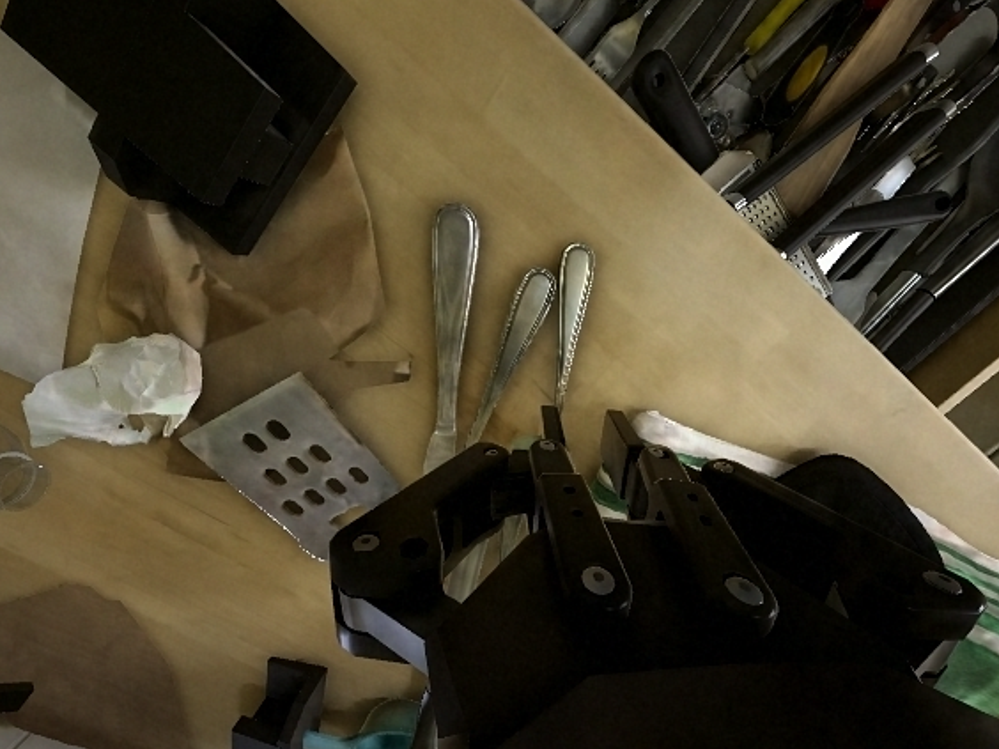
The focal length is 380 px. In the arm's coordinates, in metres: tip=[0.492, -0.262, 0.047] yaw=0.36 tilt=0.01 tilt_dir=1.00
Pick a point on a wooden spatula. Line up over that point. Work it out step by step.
Wooden spatula: pixel (904, 16)
Where the gripper would land: (563, 385)
Error right in the picture ≈ 0.225 m
Error up in the picture ≈ 0.239 m
Picture right, in the arm's axes = (cos(yaw), sin(yaw)) = (cos(0.36), sin(0.36)) = (0.936, 0.352)
Picture up, in the arm's axes = (-sin(yaw), cos(yaw)) = (-0.352, 0.936)
Move = error right × picture right + error up × picture up = 0.225 × (0.936, 0.352) + 0.239 × (-0.352, 0.936) = (0.126, 0.303) m
New position = tip + move = (0.492, -0.262) + (0.126, 0.303) = (0.618, 0.041) m
Length of the move = √(0.126² + 0.303²) = 0.328 m
Lined up already (within 0.02 m)? 0.328 ≥ 0.02, so no
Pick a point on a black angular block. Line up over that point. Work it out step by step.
Black angular block: pixel (291, 686)
Where the gripper would land: (563, 385)
Error right in the picture ≈ -0.192 m
Error up in the picture ≈ -0.264 m
Picture right, in the arm's axes = (cos(yaw), sin(yaw)) = (cos(0.36), sin(0.36)) = (0.936, 0.352)
Picture up, in the arm's axes = (-sin(yaw), cos(yaw)) = (-0.352, 0.936)
Move = error right × picture right + error up × picture up = -0.192 × (0.936, 0.352) + (-0.264) × (-0.352, 0.936) = (-0.087, -0.315) m
New position = tip + move = (0.492, -0.262) + (-0.087, -0.315) = (0.405, -0.577) m
Length of the move = √((-0.087)² + (-0.315)²) = 0.327 m
Lined up already (within 0.02 m)? 0.327 ≥ 0.02, so no
